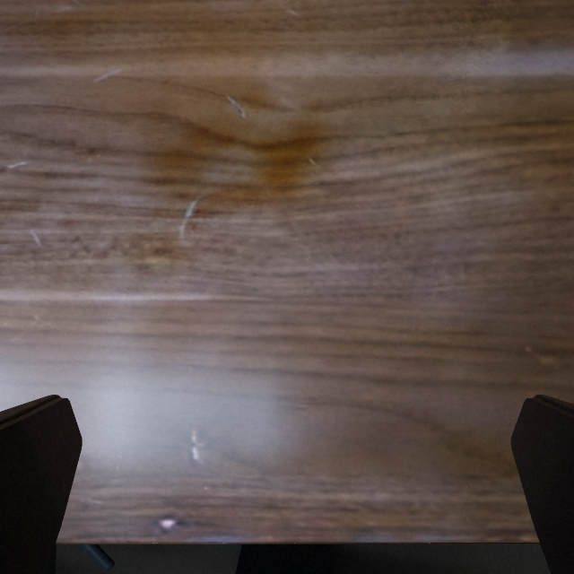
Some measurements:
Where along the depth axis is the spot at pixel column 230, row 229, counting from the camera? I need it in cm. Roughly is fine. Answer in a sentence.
Relative to the camera, the spot at pixel column 230, row 229 sits at a depth of 32 centimetres.

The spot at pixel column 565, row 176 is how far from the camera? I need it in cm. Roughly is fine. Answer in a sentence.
The spot at pixel column 565, row 176 has a depth from the camera of 32 centimetres.

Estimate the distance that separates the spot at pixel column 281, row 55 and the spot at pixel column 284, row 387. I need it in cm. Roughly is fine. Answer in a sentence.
A straight line from the spot at pixel column 281, row 55 to the spot at pixel column 284, row 387 would be 16 centimetres long.

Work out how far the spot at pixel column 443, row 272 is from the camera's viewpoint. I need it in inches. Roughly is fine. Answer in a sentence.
Relative to the camera, the spot at pixel column 443, row 272 sits at a depth of 13 inches.

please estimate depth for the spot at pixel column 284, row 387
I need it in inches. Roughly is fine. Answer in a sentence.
The spot at pixel column 284, row 387 is at a depth of 12 inches.

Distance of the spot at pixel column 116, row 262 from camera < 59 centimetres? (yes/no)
yes

